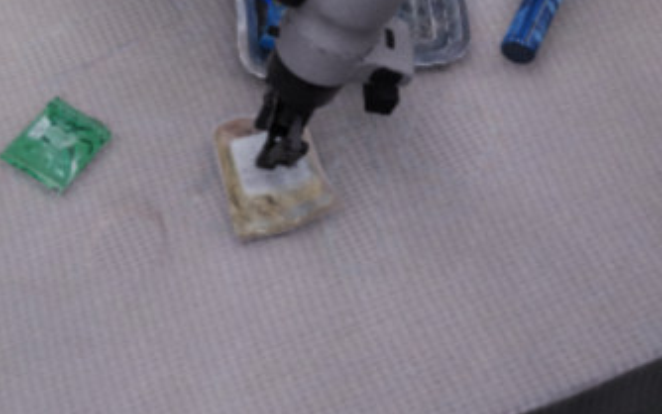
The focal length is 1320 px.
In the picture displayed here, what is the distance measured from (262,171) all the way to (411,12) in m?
0.283

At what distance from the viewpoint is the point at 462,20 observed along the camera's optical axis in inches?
58.89

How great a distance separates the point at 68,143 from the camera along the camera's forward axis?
1.435 meters

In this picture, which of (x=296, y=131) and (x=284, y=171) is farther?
(x=284, y=171)

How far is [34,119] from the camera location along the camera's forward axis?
4.774ft

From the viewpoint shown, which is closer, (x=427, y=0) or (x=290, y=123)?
(x=290, y=123)

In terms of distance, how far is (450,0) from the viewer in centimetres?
151.7

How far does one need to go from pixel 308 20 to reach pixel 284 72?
78 millimetres

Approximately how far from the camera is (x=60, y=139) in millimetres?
1438

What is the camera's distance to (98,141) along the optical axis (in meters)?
1.440

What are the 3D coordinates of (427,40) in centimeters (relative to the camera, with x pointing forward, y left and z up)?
(150.0, -10.7, 18.7)

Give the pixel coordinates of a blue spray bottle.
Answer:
(514, 44)

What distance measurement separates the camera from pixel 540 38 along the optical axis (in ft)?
4.801

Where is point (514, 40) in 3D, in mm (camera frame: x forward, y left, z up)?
(1452, -198, 180)

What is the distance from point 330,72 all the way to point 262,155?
0.568 ft

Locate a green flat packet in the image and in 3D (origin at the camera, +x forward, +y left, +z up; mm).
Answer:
[52,145], at (1435, 305, 68)

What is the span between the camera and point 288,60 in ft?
3.940

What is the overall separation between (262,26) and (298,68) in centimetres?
33.0
